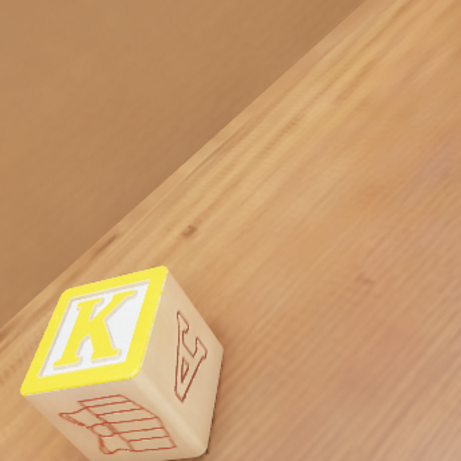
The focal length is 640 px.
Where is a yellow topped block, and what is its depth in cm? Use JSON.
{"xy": [103, 370], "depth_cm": 12.7}
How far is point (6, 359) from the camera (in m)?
0.199
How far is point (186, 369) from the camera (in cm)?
13.9
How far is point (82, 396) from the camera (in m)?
0.129
